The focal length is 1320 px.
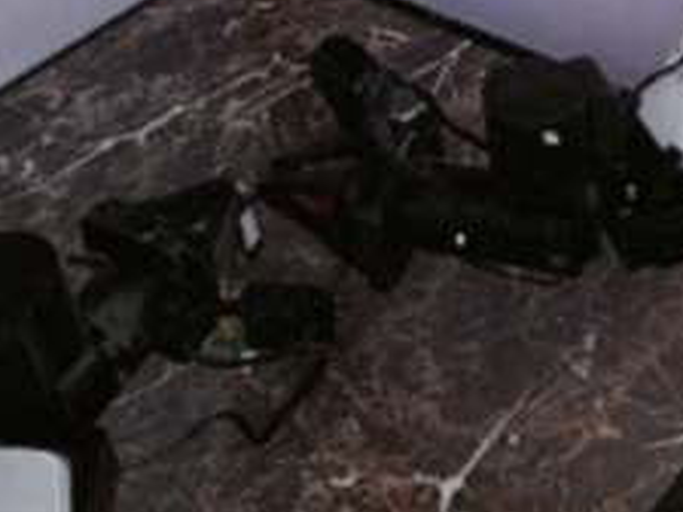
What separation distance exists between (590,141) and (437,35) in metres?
0.553

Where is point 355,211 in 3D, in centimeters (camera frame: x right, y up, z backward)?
(0.8, 2.6, -77.4)

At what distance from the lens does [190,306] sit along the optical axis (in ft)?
2.540

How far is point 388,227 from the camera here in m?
0.756

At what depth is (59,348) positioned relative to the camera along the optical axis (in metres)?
0.672

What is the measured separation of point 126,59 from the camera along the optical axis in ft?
4.094

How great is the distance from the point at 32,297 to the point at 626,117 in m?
0.350

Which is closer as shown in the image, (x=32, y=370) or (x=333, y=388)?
(x=32, y=370)

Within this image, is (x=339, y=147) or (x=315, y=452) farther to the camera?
(x=315, y=452)

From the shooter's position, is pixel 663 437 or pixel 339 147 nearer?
pixel 339 147

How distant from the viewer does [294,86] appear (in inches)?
47.14

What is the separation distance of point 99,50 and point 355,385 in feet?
1.628

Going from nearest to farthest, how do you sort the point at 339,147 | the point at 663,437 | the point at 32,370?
the point at 32,370
the point at 339,147
the point at 663,437

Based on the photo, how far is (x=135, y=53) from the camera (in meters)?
1.254

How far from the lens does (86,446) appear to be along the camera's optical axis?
688mm

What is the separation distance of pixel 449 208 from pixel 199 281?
0.494 ft

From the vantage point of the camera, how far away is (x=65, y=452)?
2.094 ft

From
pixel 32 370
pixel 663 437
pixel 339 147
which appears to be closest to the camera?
pixel 32 370

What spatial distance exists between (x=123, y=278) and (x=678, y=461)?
0.383m

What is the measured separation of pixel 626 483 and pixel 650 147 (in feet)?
0.785

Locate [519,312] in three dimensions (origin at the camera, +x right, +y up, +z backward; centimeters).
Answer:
(13.2, -4.2, -97.2)

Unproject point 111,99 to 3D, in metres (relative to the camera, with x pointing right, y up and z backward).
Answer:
(-0.207, 0.142, -1.204)

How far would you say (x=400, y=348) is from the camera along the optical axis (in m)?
0.955
